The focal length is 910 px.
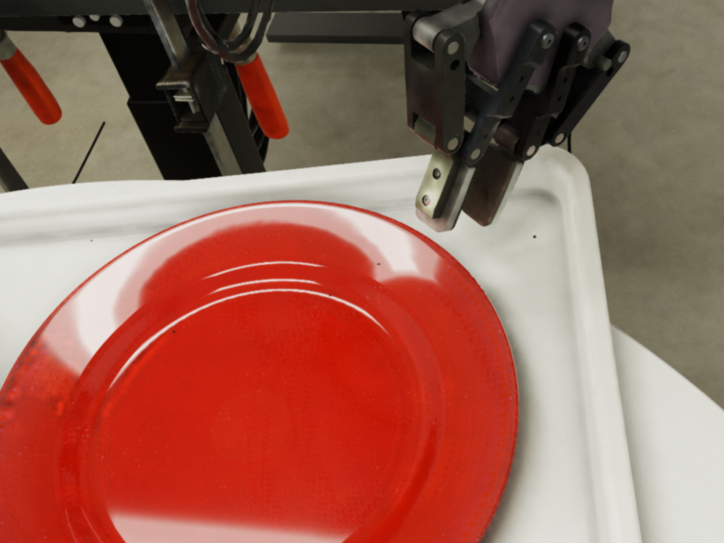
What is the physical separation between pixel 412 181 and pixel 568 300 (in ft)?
0.361

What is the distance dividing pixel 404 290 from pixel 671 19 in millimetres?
1379

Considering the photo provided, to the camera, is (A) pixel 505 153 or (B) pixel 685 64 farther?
(B) pixel 685 64

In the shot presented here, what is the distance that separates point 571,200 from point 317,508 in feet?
0.653

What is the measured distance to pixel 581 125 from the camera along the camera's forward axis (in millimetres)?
1527

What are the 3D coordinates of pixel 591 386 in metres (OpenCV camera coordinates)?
(0.101, 0.051, 0.403)

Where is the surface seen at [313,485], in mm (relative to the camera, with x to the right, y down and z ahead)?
(-22, 98, 419)

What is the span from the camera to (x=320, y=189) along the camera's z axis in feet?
1.683

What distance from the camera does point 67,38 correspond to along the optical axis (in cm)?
195.9

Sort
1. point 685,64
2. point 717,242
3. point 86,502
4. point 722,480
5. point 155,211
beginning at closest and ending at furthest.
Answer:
point 722,480, point 86,502, point 155,211, point 717,242, point 685,64

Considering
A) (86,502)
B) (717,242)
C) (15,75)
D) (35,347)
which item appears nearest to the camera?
(86,502)

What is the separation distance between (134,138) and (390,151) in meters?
0.498

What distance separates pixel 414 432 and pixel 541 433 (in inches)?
2.29

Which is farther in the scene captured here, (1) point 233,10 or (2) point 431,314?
(1) point 233,10

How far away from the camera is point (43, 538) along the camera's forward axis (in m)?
0.414

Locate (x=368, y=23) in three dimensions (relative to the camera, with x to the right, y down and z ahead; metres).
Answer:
(0.012, -0.464, 1.710)

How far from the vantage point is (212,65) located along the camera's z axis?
1.944 feet

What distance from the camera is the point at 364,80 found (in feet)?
5.575

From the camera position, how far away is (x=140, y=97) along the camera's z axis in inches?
29.70

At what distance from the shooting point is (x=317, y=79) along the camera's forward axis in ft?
5.659

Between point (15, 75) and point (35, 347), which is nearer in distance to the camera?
point (35, 347)

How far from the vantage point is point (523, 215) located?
0.499 metres

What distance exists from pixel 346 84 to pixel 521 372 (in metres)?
1.326
